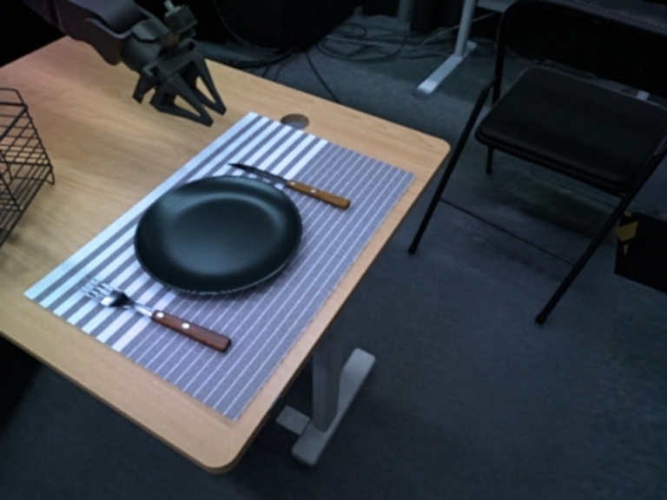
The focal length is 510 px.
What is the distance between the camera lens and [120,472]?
1089 millimetres

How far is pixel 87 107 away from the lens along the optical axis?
86.7cm

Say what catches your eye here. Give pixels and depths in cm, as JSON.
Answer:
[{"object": "black wire utensil basket", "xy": [50, 169], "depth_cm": 71.1}, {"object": "knife", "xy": [322, 194], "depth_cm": 71.8}, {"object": "folding chair", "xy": [617, 161], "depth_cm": 120.4}, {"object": "fork", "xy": [208, 341], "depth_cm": 55.5}, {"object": "dark round dish", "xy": [223, 256], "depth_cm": 64.0}]

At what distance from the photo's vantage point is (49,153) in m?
0.782

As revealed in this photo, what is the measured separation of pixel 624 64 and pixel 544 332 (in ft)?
2.222

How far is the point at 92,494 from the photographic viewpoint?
1.059 metres

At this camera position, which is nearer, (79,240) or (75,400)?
(79,240)

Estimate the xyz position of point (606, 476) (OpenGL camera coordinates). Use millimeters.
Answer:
(594, -494, -1114)

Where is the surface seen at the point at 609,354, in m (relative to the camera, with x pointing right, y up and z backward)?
(0.710, -0.269, -1.319)

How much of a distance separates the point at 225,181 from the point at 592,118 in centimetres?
102.4

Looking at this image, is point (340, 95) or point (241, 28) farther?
point (241, 28)

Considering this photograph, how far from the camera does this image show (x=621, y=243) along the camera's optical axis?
5.170 ft

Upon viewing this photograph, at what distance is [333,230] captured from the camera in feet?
2.249

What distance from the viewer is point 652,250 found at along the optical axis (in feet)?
5.119

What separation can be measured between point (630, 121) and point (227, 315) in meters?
1.187

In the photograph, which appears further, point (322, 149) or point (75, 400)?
point (75, 400)

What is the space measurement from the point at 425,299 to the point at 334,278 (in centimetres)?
83.5

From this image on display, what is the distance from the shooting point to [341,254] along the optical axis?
2.156ft
